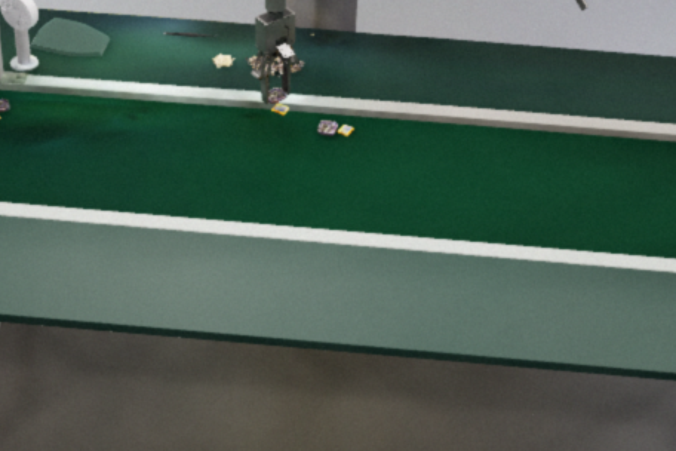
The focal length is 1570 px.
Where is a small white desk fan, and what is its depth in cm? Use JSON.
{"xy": [15, 15], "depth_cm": 367.1}
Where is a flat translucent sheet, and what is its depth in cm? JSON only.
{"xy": [91, 39], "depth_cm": 385.5}
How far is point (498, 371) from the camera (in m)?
4.102
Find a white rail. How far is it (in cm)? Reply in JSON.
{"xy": [451, 114], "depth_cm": 368.2}
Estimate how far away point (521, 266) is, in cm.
326.3
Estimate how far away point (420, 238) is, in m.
3.319
